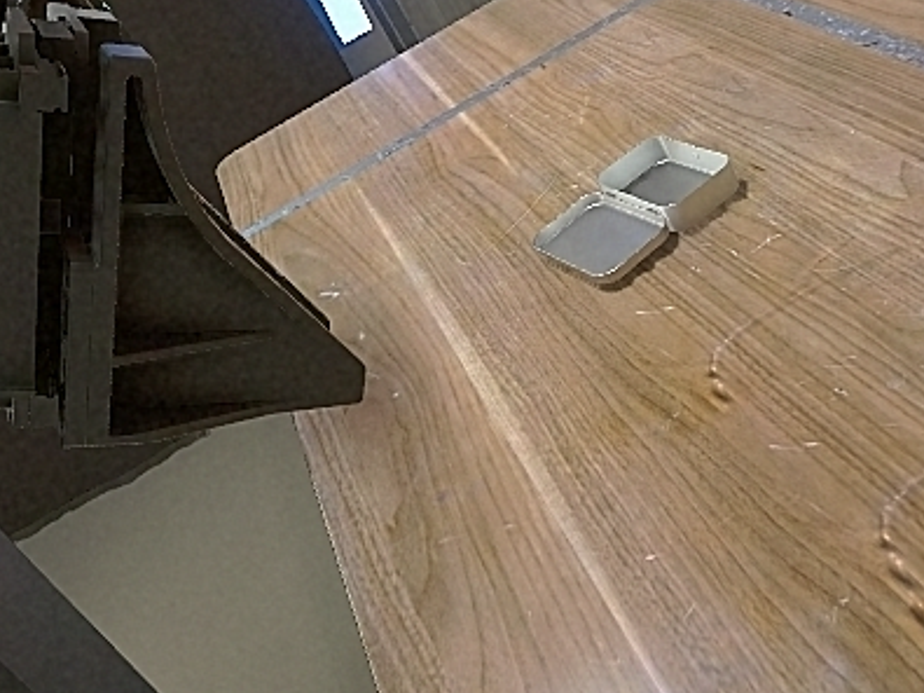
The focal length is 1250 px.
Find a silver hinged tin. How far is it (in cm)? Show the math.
Pixel: (684, 172)
Endpoints: (560, 264), (710, 151)
Apparent size = sqrt((710 - 560)^2 + (264 - 151)^2) = 188 px
Actual size: about 12.4 cm
Depth = focal length * actual size / apparent size = 1250 * 12.4 / 188 = 82.4 cm
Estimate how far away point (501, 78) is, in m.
1.108
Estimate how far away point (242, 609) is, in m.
2.132
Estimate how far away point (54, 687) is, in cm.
82.7
